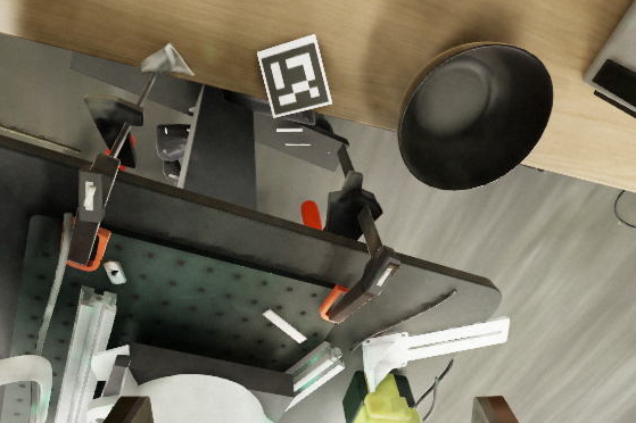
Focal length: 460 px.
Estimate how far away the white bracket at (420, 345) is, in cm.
53.3
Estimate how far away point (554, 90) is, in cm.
56.2
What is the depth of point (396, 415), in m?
0.494
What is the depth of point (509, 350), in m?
1.899
